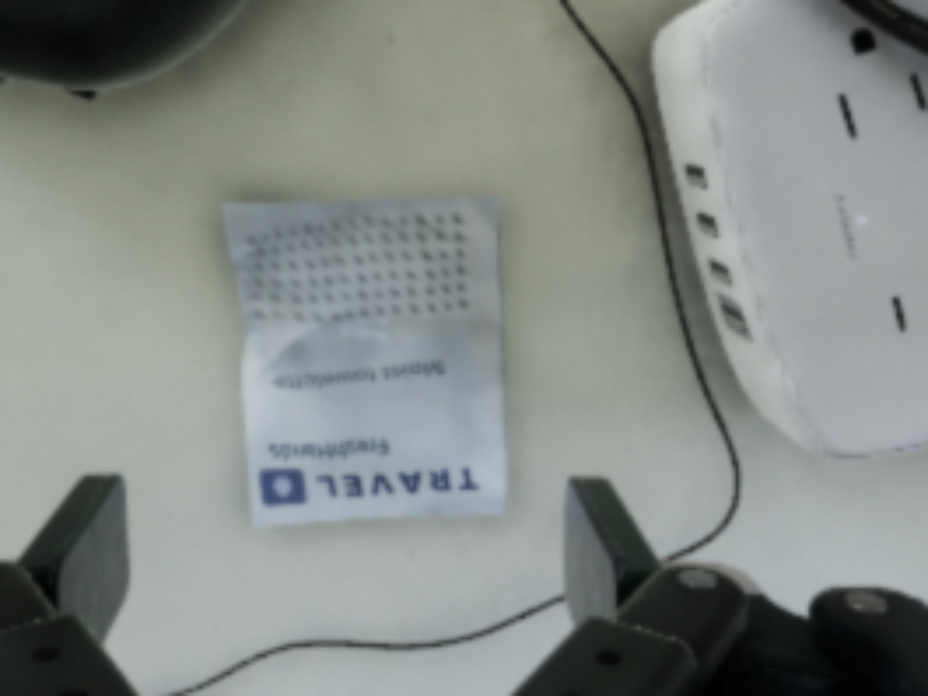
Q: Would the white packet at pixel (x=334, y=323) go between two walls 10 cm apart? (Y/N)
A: Y.
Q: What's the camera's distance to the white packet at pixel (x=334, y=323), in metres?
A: 0.227 m.
